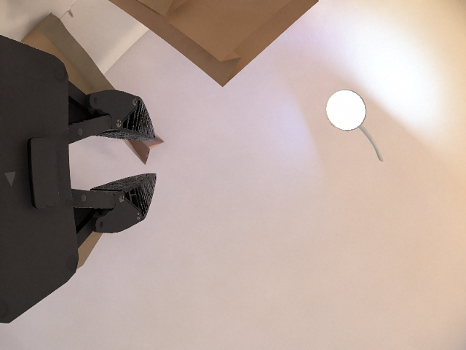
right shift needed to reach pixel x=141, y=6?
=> No.
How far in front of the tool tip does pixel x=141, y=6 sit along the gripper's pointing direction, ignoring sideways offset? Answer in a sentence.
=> Moving straight along its axis, the tool tip reaches the level of pixel x=141, y=6 after 53mm.
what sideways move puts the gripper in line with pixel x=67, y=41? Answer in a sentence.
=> Centering the tool tip on pixel x=67, y=41 calls for a sideways translation of 173mm to the left.
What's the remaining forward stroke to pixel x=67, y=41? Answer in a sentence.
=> The along-axis distance from the fingertips to pixel x=67, y=41 works out to 45mm.
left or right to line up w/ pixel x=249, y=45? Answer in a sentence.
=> To reach pixel x=249, y=45, the hand has to go right.
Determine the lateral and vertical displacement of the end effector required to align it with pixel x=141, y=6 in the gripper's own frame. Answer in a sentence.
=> The sideways and vertical offset from the gripper's axis to pixel x=141, y=6 is 53mm to the left and 197mm up.
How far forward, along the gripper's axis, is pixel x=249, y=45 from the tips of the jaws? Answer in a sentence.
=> To be level with pixel x=249, y=45, the gripper must still advance 85mm.
